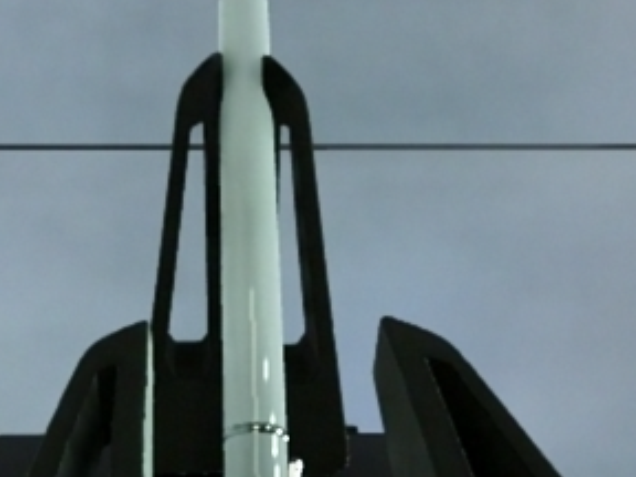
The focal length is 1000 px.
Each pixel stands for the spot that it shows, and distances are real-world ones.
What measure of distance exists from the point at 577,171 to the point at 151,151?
0.820 feet

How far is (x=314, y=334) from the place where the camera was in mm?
178

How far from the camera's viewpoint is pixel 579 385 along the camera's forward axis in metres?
0.744

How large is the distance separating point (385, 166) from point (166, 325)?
43.4cm

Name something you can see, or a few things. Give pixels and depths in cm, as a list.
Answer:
- white pen (252, 299): 15.0 cm

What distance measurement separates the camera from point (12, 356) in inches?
26.34

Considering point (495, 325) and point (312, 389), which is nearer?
point (312, 389)

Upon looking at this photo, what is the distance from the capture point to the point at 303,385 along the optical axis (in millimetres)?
175

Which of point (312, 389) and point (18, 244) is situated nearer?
point (312, 389)

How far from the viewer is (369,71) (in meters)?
0.555

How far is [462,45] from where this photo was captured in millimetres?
551

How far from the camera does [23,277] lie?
62.3cm

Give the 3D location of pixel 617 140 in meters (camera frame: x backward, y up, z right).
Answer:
(-0.602, 0.054, 0.169)

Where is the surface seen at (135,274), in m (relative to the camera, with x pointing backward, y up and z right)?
(-0.632, -0.023, -0.117)

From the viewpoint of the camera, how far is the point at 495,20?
1.785 ft

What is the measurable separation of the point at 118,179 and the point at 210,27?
0.111m

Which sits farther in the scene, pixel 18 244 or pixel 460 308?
pixel 460 308

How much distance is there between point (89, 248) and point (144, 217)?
43 mm
